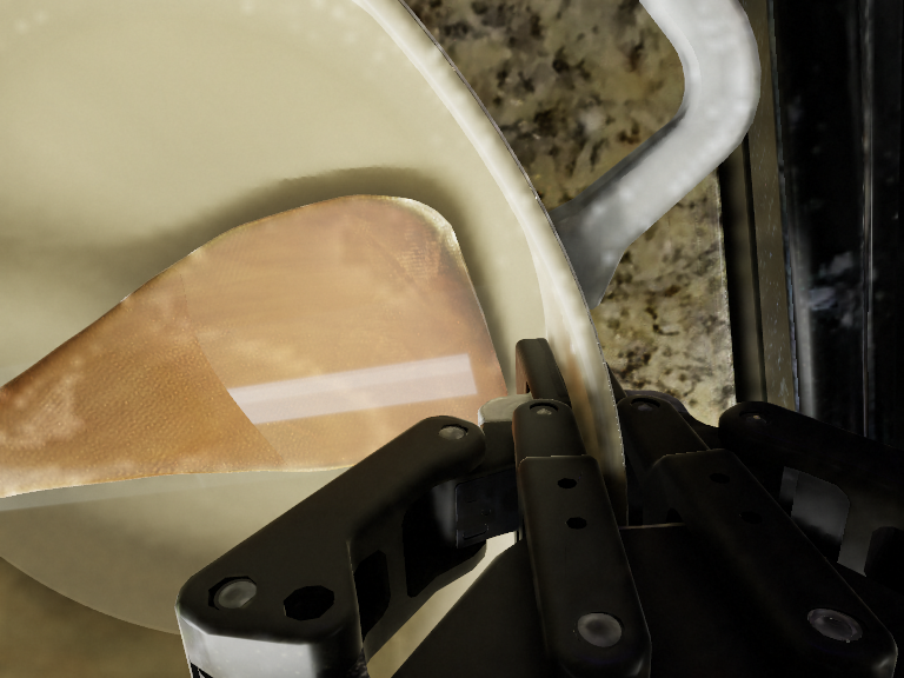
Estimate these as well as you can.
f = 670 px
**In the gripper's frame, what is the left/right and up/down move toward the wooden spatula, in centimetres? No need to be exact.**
Left: 13 cm; down: 1 cm.

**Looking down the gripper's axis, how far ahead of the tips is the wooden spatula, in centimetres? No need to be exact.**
About 1 cm.

